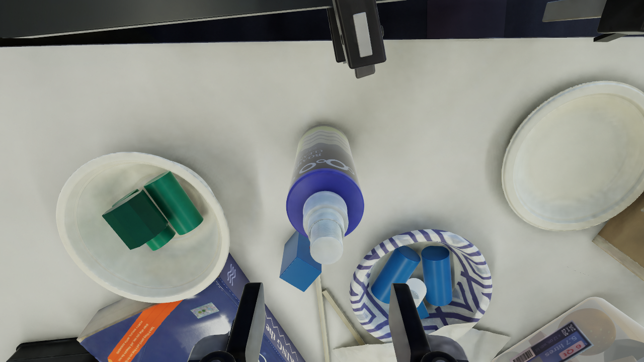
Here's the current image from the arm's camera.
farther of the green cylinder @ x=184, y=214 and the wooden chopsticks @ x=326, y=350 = The wooden chopsticks
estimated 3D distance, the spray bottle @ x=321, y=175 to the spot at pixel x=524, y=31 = 1057 millimetres
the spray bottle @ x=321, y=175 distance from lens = 228 millimetres
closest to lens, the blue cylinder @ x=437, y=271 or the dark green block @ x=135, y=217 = The dark green block
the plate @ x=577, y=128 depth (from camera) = 355 millimetres
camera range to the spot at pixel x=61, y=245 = 407 millimetres
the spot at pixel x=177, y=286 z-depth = 363 millimetres
